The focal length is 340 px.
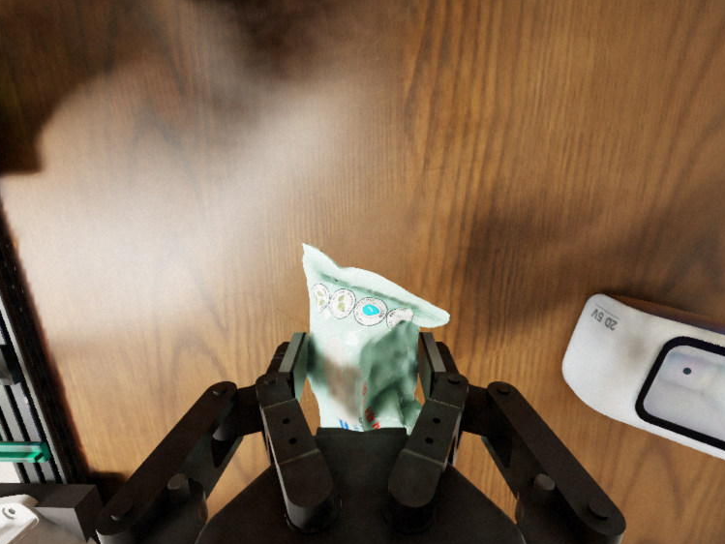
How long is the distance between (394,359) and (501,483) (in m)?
0.308

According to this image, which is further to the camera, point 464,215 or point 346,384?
point 464,215

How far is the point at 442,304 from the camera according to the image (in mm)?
316

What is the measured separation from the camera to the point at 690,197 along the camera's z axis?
0.273m

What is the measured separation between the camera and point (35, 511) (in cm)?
36.2

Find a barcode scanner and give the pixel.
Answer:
[648, 355]

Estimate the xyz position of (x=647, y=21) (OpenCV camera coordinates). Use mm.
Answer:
(205, -181, 242)

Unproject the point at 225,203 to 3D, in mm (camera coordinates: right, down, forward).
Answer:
(-123, -61, 305)

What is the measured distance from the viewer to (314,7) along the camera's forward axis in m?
0.257

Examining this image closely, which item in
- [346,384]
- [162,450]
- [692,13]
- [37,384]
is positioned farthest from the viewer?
[37,384]

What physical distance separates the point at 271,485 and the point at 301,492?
16 mm

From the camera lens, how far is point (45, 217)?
12.71 inches

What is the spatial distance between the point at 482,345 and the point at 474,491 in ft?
0.797

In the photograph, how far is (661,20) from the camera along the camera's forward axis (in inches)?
9.51

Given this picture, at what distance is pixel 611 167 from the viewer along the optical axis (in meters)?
0.271

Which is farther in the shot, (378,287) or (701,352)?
(701,352)

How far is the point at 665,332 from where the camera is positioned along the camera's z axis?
243mm

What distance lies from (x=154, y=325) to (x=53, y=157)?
0.575 feet
